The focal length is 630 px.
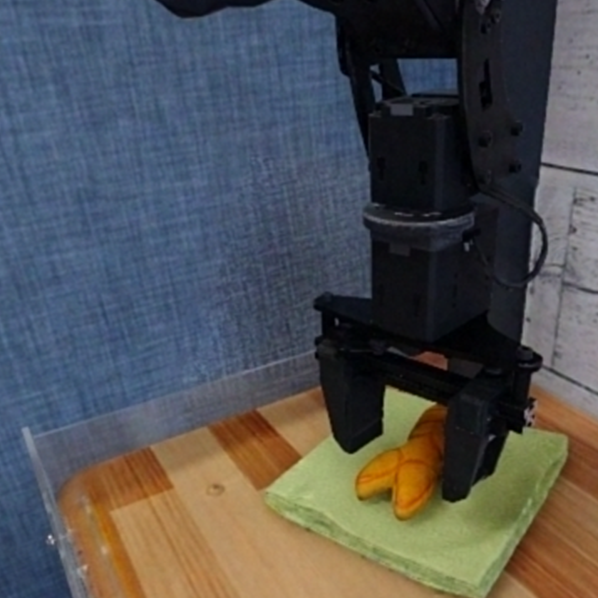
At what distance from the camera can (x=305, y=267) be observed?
419 millimetres

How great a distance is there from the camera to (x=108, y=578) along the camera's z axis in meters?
0.25

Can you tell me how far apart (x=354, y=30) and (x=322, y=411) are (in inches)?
7.91

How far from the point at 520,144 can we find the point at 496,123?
0.10 meters

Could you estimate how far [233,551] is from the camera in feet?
0.83

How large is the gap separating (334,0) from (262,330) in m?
0.26

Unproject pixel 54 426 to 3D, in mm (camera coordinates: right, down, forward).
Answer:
(-143, 76, 372)

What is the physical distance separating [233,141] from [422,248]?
18.9 cm

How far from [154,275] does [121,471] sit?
0.383 ft

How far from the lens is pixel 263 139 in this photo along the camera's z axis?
38.1 cm

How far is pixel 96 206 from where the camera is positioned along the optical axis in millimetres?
349

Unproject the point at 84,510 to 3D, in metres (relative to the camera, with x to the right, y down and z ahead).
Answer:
(-0.099, 0.098, 0.288)

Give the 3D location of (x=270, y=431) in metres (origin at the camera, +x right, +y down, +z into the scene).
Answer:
(-0.015, 0.071, 0.333)

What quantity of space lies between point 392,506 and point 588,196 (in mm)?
168

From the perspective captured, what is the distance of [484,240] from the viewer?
0.24 m

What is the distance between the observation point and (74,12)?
0.32m

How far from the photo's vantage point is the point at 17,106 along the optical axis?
32.0 cm

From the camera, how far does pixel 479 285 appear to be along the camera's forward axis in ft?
0.81
